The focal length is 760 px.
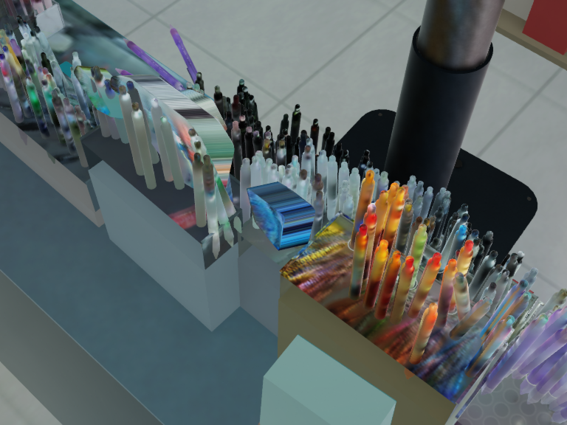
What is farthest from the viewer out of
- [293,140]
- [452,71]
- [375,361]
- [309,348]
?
[452,71]

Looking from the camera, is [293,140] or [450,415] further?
[293,140]

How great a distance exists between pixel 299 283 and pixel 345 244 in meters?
0.06

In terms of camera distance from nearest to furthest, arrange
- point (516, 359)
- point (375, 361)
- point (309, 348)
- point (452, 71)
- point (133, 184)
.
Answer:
point (309, 348)
point (516, 359)
point (375, 361)
point (133, 184)
point (452, 71)

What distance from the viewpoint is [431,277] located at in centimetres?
55.4

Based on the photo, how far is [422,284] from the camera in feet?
1.86

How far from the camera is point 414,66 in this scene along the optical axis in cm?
145.6

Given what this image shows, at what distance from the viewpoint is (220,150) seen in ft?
2.17

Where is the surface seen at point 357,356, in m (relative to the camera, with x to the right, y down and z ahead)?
(0.063, 0.123, 0.646)

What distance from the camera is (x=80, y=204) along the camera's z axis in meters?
0.93

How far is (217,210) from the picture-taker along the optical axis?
27.70 inches

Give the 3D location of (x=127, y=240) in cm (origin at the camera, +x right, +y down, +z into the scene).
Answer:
(-18.1, 3.3, 87.8)

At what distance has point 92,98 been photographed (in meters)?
0.74

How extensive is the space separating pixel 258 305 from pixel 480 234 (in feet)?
3.81

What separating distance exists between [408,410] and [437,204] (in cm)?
25.3

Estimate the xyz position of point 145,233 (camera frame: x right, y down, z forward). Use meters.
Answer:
(-0.148, 0.023, 0.810)

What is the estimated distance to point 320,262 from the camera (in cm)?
64.8

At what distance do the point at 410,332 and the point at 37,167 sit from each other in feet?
1.85

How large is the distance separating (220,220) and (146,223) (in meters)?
0.11

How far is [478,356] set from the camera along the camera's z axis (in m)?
0.56

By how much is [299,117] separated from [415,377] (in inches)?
13.58

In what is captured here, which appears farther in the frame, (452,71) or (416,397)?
(452,71)

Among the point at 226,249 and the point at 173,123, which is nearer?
the point at 173,123
